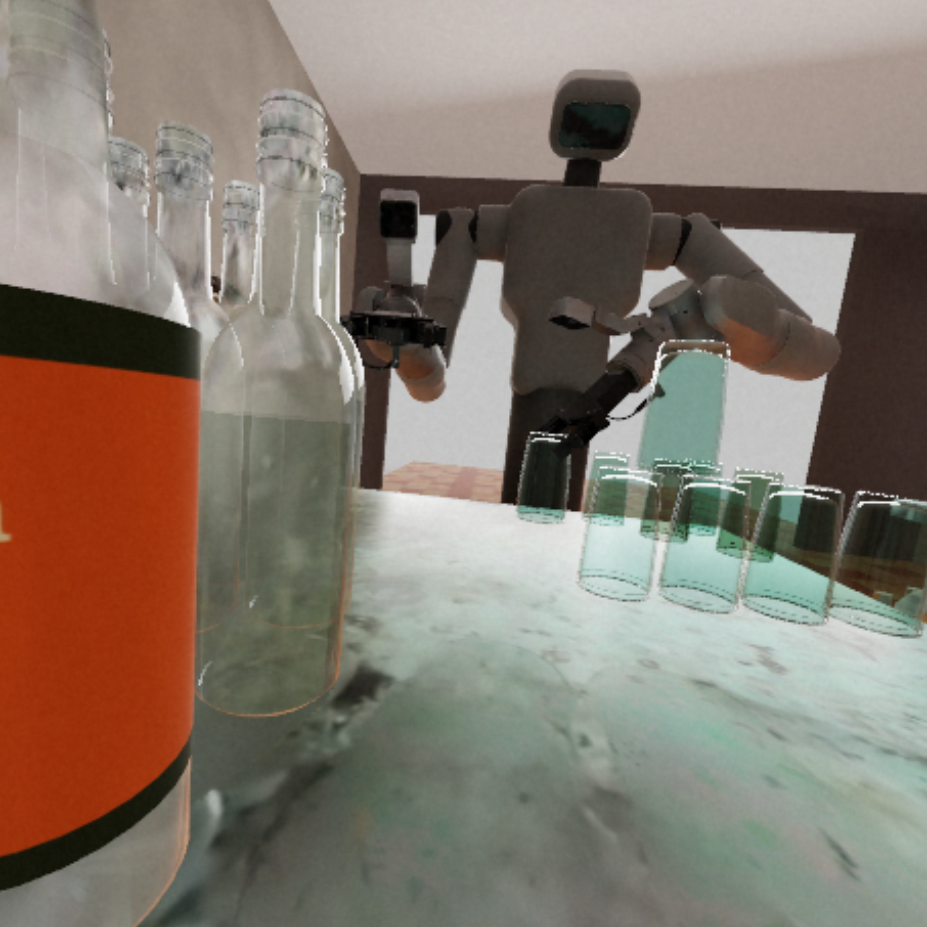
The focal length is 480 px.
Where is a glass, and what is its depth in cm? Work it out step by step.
Position in the image: (535, 506)
Endpoints: (540, 523), (547, 434)
Size in the image = √((547 − 540)² + (523 − 434)²) = 89 px
Actual size ≈ 11.2 cm
Distance from the camera = focal length × actual size / size in the image = 480 × 11.2 / 89 = 60.4 cm
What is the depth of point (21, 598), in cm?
9.2
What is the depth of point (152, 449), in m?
0.107
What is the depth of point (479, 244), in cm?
93.1
